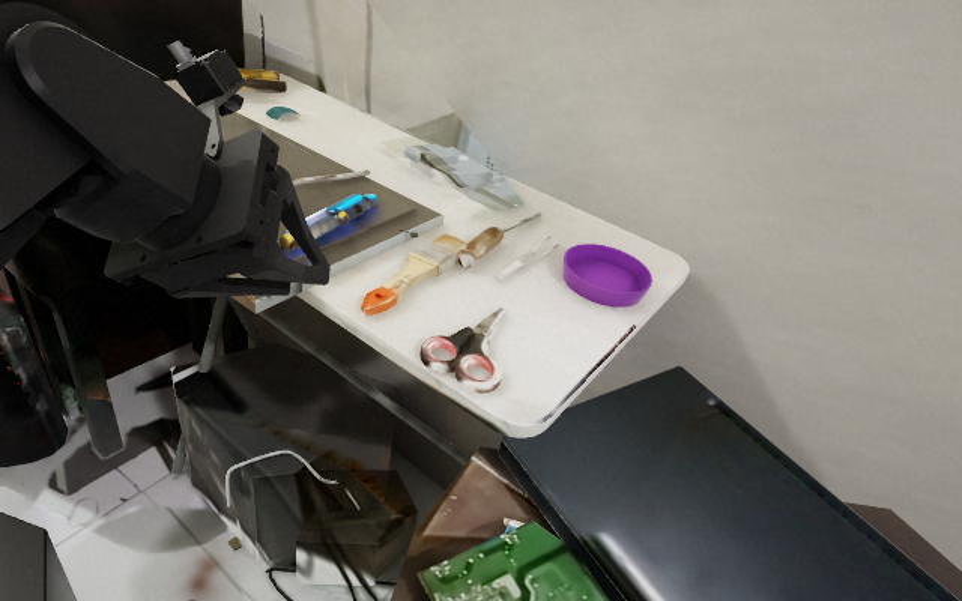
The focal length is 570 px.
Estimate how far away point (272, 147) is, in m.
0.303
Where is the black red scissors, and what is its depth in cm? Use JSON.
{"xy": [460, 341], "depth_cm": 47.9}
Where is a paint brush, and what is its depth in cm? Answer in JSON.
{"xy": [390, 292], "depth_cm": 51.6}
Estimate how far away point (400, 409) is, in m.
0.846
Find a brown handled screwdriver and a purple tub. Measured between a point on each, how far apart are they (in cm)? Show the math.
Brown handled screwdriver: pixel (493, 238), depth ≈ 61.5 cm
Purple tub: pixel (582, 274), depth ≈ 62.0 cm
Difference across the image ≈ 10.4 cm
Depth difference = 62.0 - 61.5 = 0.5 cm
Distance = √(difference across the image² + depth difference²) = √(10.4² + 0.5²) = 10.4 cm
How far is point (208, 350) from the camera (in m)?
1.050
